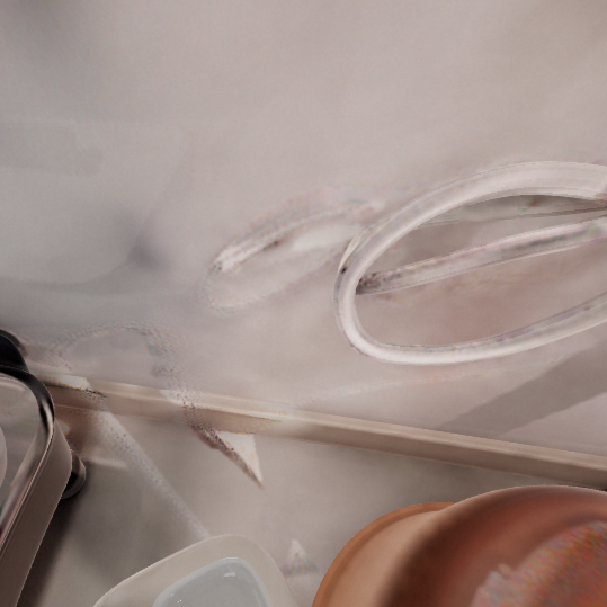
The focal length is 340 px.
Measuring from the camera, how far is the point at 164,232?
176 mm

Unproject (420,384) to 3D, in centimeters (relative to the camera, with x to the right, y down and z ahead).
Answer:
(7.8, 6.9, 26.7)

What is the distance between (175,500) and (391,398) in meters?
0.214

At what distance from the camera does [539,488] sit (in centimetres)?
17.5

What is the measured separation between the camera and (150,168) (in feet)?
0.504

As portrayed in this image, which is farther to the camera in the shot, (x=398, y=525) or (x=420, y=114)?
(x=398, y=525)

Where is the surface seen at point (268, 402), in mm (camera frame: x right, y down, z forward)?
(-39, 100, 300)

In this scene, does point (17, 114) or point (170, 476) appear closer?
point (17, 114)

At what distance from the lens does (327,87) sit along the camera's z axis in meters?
0.138

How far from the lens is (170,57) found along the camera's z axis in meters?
0.129

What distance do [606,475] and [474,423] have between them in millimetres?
138

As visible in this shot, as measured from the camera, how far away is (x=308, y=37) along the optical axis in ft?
0.424

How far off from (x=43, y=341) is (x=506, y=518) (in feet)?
1.077

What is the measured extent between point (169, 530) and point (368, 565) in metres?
0.177

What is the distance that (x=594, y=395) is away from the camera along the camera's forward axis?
26.7 centimetres

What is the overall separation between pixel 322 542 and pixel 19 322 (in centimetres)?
31.6

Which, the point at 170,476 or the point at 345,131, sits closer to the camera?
the point at 345,131

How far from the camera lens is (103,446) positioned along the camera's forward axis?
0.934 ft

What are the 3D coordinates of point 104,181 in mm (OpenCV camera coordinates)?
(-97, -52, 157)

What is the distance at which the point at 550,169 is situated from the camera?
0.114 meters

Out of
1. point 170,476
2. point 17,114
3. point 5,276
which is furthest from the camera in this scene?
point 170,476

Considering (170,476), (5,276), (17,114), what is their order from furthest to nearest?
(170,476)
(5,276)
(17,114)

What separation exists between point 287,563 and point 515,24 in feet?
1.089
